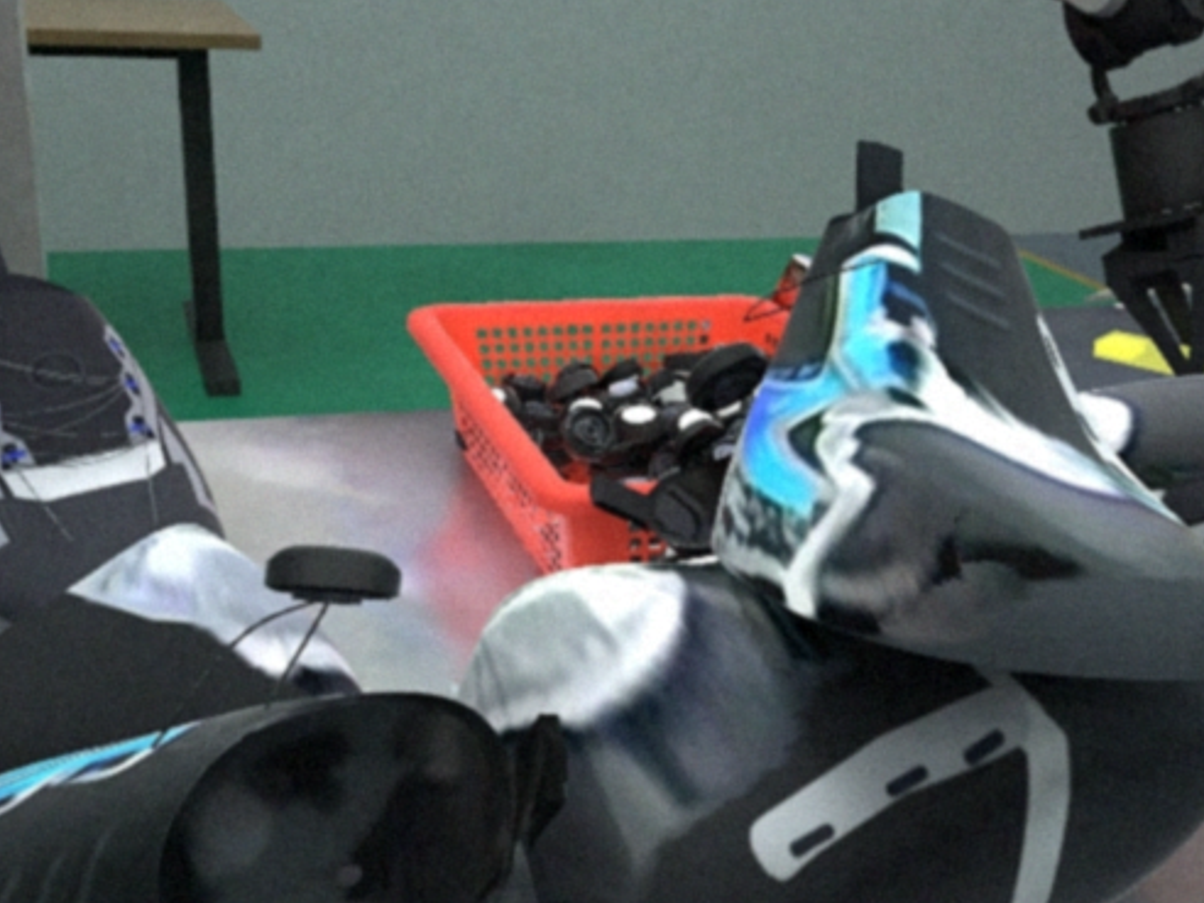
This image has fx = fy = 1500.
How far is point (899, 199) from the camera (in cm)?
46.6
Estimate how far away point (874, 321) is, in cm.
43.2
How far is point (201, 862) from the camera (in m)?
0.301
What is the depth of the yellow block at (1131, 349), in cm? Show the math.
Actual span ≈ 4.5 cm
Edges: (1094, 340), (1164, 357)
Span in pixels = √((1164 - 1094)² + (357 - 340)²) = 72 px
Distance from the camera = focal length × actual span / span in pixels = 1500 × 4.5 / 72 = 93.8 cm
